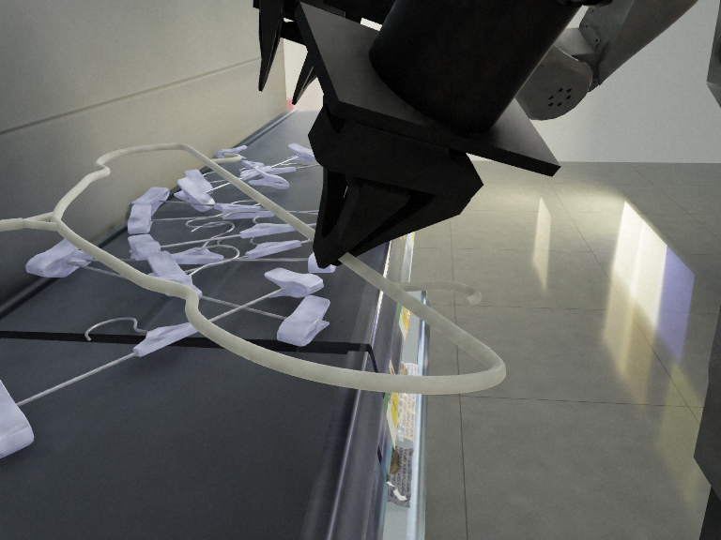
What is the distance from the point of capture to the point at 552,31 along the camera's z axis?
0.224 metres

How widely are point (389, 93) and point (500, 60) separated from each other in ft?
0.131

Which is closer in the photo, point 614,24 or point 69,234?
point 69,234

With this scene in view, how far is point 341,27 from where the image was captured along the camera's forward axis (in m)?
0.257

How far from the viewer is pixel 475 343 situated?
0.218 meters

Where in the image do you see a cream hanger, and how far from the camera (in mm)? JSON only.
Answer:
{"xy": [143, 280], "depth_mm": 264}

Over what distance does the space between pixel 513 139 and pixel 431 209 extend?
42 millimetres

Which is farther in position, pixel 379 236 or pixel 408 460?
pixel 408 460

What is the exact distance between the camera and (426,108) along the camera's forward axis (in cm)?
23.7

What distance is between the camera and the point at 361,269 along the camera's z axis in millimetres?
286

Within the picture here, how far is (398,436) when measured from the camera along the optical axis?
1126 millimetres

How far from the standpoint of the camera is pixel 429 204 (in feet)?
0.868

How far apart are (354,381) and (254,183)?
0.701 m

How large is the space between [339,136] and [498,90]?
5.9cm

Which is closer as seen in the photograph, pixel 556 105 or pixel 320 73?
pixel 320 73

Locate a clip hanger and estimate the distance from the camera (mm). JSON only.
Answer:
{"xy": [192, 189], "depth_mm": 811}

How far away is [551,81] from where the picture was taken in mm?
900

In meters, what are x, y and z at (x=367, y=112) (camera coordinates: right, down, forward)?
(0.002, -0.052, 0.222)

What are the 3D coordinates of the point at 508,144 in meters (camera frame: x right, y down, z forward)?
(0.057, -0.048, 0.256)
